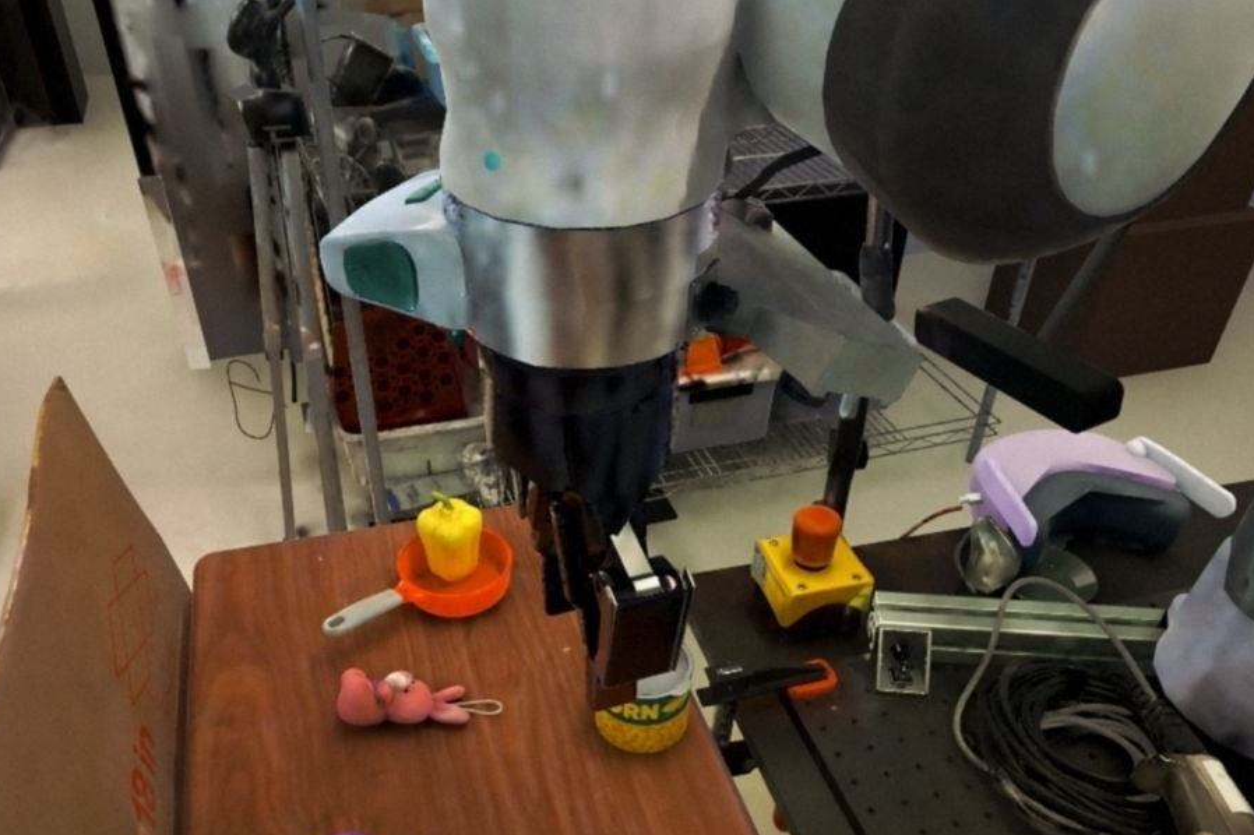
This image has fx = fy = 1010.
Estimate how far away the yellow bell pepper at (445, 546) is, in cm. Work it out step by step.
Real size ≈ 6.3 cm
Endpoints: (442, 577), (452, 498)
Size in the image = √((452 − 442)² + (577 − 498)²) = 80 px
Distance = focal length × real size / size in the image = 1010 × 6.3 / 80 = 79.5 cm
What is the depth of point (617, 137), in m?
0.27
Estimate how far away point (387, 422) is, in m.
1.97
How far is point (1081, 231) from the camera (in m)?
0.24
